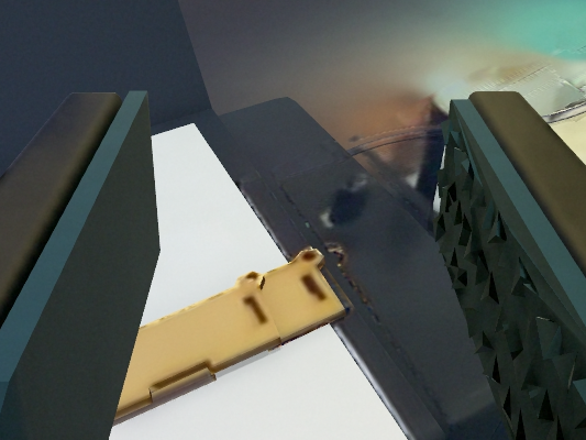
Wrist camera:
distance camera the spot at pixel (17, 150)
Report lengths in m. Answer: 0.312
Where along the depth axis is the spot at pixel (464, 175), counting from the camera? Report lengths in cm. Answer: 8.1
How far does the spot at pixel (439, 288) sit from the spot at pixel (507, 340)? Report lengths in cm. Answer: 18.2
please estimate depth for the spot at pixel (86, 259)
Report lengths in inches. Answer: 2.5
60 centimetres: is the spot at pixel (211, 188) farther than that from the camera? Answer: No.
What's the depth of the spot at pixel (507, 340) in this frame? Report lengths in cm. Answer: 6.6
